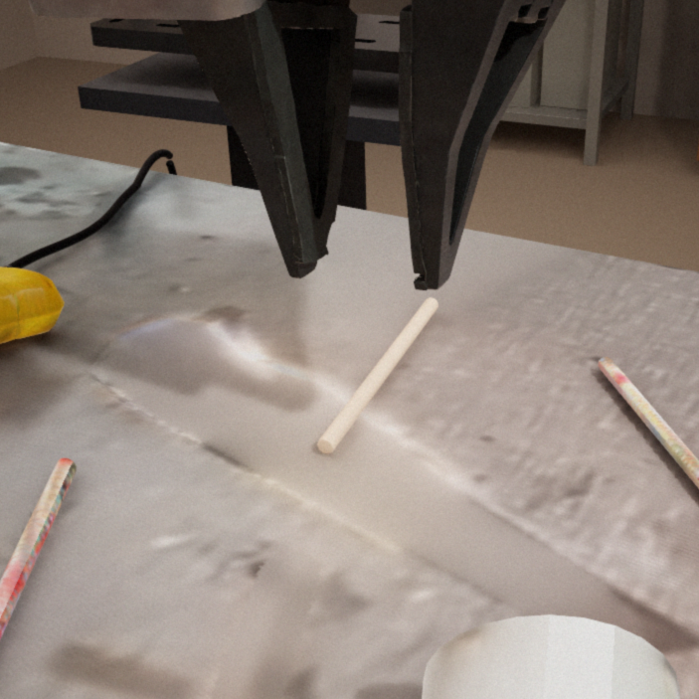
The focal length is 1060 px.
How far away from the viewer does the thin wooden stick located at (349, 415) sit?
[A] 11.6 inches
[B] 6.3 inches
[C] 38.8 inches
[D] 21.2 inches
A
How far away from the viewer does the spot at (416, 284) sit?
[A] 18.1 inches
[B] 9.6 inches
B
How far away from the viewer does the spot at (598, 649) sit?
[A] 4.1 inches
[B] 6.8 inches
B
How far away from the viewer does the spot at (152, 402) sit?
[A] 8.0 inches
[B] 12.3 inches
B
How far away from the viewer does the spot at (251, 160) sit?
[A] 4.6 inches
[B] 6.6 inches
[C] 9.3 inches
C
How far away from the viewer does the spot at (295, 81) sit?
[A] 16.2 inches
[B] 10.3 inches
B
